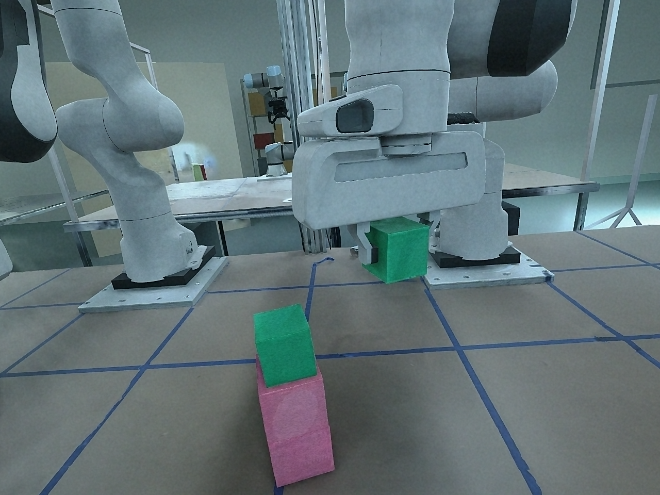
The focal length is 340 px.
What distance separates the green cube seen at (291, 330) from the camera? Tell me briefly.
Depth: 11.6 inches.
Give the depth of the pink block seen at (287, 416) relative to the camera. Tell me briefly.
12.2 inches from the camera.
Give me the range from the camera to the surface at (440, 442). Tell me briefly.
I'd estimate 14.5 inches.
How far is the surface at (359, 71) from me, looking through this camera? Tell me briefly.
Depth: 10.7 inches.
